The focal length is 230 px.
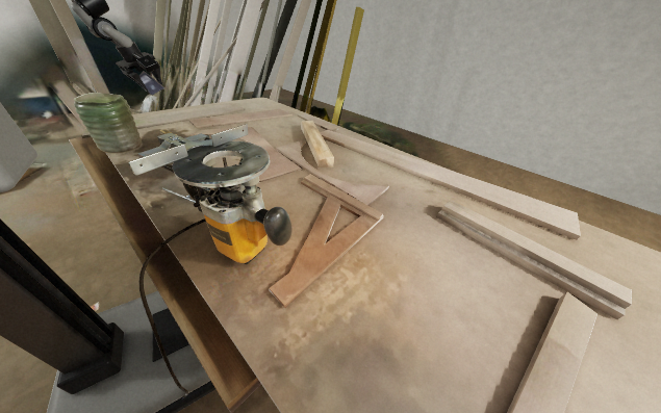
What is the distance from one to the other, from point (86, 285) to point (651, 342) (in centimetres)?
216.5

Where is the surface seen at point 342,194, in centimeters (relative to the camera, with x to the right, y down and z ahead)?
(4.8, -4.3, 76.5)

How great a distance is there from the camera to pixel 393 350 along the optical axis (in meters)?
0.431

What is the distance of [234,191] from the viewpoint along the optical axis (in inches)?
18.20

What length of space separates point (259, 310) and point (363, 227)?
0.332m

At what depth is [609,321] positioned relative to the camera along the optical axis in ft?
1.609

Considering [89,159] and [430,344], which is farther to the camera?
[89,159]

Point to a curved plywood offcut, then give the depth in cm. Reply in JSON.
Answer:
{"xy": [377, 190], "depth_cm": 80.8}

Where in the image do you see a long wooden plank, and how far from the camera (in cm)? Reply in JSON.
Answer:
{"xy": [473, 185], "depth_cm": 86.3}

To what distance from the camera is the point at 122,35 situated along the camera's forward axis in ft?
2.408

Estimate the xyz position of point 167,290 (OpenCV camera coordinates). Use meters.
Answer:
(-0.363, 0.188, 0.554)

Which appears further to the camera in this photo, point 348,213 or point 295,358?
point 348,213

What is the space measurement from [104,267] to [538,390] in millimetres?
1961

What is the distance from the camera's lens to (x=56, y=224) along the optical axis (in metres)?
1.701

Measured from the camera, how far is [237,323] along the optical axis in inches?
18.04

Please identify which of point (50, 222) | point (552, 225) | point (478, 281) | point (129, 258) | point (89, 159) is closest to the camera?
point (478, 281)

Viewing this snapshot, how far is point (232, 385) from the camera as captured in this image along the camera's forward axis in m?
0.428

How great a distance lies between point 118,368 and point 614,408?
131.1cm

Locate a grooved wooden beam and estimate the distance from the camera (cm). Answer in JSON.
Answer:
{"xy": [594, 289], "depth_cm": 51.6}

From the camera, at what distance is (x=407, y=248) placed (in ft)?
2.042
